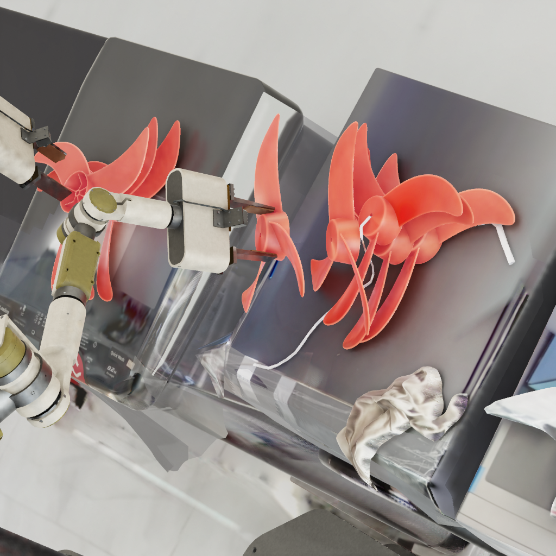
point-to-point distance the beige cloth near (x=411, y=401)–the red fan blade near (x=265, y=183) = 0.43 m
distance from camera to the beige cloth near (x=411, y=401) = 3.16 m
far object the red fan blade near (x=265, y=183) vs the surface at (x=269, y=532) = The surface at (x=269, y=532)
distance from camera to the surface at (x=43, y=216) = 3.91 m
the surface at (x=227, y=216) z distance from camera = 3.19 m
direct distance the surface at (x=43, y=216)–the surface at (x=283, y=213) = 0.77 m
